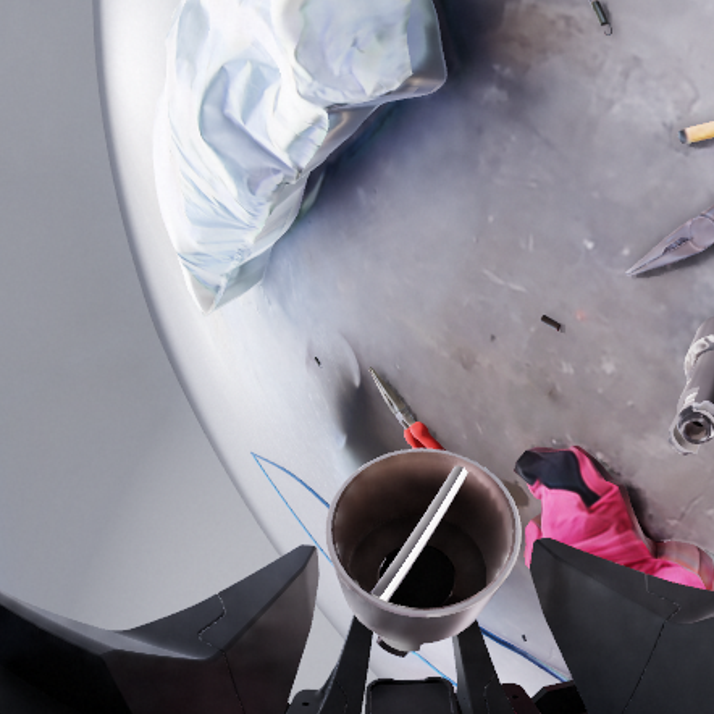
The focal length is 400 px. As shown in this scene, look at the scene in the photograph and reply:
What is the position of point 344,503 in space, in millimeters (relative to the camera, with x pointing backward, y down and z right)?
(-91, 35, -3)

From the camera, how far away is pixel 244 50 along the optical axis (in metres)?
0.24

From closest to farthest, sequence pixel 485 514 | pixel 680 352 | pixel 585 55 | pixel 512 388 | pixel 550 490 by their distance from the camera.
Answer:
pixel 485 514
pixel 585 55
pixel 680 352
pixel 550 490
pixel 512 388

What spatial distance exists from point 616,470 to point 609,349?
0.10m

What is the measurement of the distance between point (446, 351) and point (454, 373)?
24 millimetres

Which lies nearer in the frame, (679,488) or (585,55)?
(585,55)

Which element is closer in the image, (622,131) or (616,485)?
(622,131)

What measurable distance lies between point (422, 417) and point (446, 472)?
0.38 metres

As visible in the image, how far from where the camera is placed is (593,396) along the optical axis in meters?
0.26

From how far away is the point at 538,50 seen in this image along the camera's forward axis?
0.575 feet

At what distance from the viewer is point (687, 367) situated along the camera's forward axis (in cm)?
16.3

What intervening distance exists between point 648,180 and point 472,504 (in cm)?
19.9

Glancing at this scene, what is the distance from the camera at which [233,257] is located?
57.5 cm

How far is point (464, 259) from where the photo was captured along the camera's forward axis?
0.31 metres

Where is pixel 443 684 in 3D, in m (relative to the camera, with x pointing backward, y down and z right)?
(-0.172, 0.187, 0.044)

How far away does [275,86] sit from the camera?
0.854ft

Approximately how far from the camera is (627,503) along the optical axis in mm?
251

